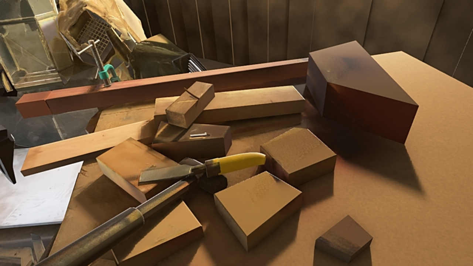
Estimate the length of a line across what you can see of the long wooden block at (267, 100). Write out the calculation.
Physical size ~ 23.3 cm
Edges: (204, 108), (303, 97)
Apparent size = sqrt((303 - 204)**2 + (108 - 97)**2) = 100 px
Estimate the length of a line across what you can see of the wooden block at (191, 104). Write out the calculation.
Physical size ~ 5.6 cm
Edges: (181, 95), (200, 112)
Apparent size = sqrt((200 - 181)**2 + (112 - 95)**2) = 25 px
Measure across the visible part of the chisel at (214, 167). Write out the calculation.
Physical size ~ 21.4 cm
Edges: (138, 181), (265, 158)
Apparent size = sqrt((265 - 138)**2 + (181 - 158)**2) = 129 px
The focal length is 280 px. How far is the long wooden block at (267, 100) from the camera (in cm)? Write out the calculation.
Distance = focal length * physical size / apparent size = 280 * 23.3 / 100 = 65.2 cm
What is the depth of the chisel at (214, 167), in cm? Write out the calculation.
Distance = focal length * physical size / apparent size = 280 * 21.4 / 129 = 46.4 cm
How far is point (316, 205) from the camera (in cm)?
45.2
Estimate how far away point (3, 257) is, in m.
1.240
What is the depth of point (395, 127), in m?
0.551
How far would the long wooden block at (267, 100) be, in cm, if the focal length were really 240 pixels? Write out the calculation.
Distance = focal length * physical size / apparent size = 240 * 23.3 / 100 = 55.9 cm
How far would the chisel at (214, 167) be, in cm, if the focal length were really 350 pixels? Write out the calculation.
Distance = focal length * physical size / apparent size = 350 * 21.4 / 129 = 58.1 cm
